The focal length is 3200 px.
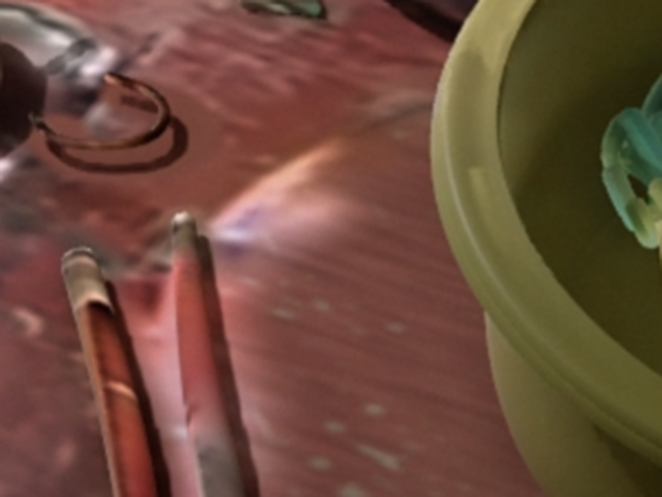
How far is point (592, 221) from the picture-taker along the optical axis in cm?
79.0

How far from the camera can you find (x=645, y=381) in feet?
2.160

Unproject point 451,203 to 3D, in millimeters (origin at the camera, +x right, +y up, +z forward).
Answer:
(26, 10, 697)

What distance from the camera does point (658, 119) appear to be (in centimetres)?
77.9

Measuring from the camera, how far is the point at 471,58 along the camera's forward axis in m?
0.729

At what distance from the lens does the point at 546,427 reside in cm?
70.8

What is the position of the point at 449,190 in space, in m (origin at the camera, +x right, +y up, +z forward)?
(0.026, 0.013, 0.700)

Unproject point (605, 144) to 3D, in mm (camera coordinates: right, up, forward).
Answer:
(67, 25, 780)

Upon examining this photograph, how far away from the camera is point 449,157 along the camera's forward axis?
2.315ft

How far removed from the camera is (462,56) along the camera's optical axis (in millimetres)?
730

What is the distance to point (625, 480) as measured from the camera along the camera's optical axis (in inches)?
27.05

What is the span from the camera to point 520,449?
0.734m
